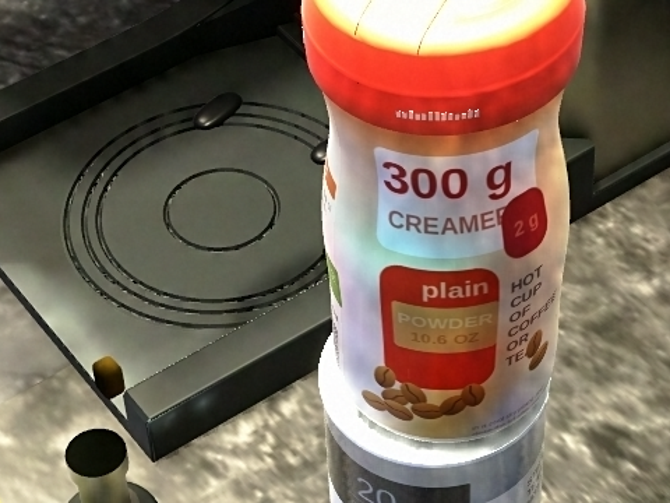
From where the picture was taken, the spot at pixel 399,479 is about 65.5 cm away.
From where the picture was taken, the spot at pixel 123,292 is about 92.4 cm away.
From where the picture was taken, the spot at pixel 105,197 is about 96.6 cm away.
